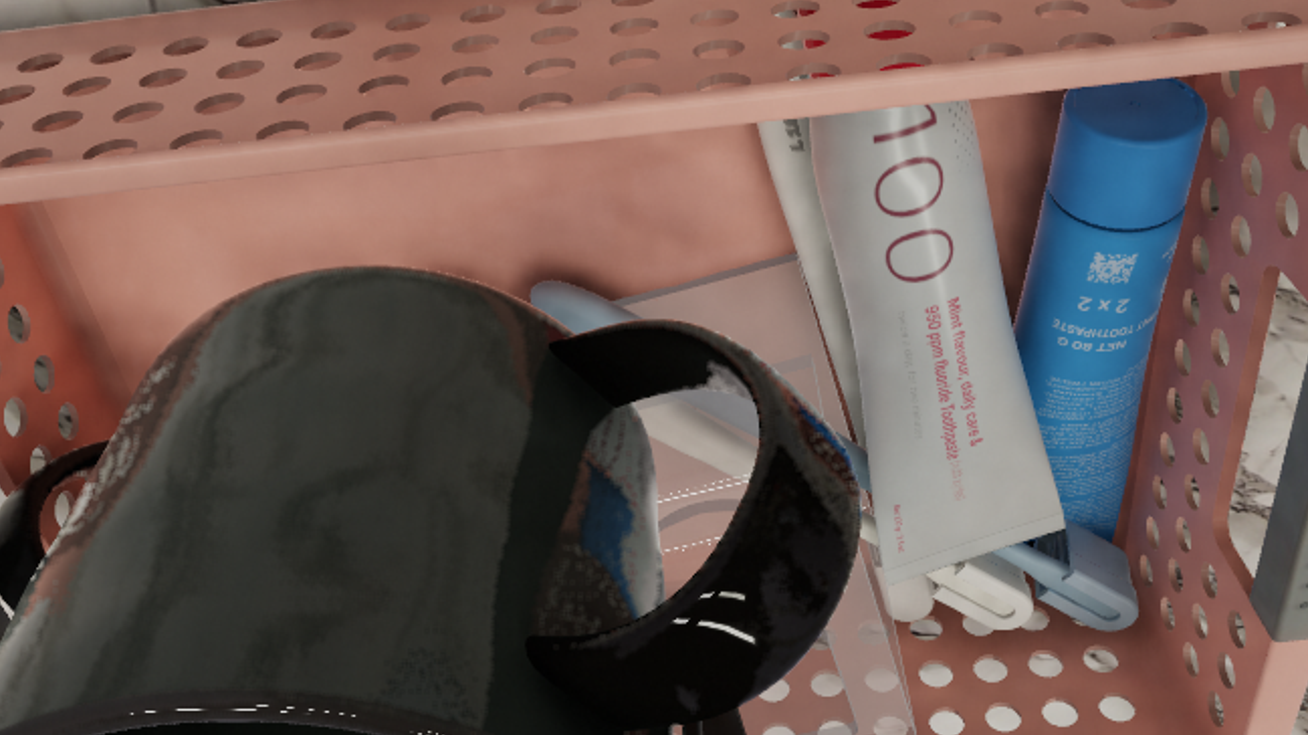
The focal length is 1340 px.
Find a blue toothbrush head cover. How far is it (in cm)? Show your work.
Location: (1093, 552)
Edge pixels: (1067, 613), (1107, 541)
Apparent span = √((1107 - 1067)² + (613 - 541)²) = 82 px
Physical span ≈ 2.4 cm
Distance from the camera = focal length × physical span / apparent span = 1340 × 2.4 / 82 = 39.2 cm
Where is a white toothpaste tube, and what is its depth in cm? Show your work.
Location: (957, 342)
Edge pixels: (856, 350), (1011, 323)
Apparent span = √((1011 - 856)² + (350 - 323)²) = 157 px
Physical span ≈ 3.6 cm
Distance from the camera = focal length × physical span / apparent span = 1340 × 3.6 / 157 = 30.7 cm
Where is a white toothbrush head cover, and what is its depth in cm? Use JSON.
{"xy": [988, 574], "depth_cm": 35.5}
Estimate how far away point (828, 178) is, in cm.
28.2
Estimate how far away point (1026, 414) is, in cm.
32.3
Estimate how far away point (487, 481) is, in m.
0.161
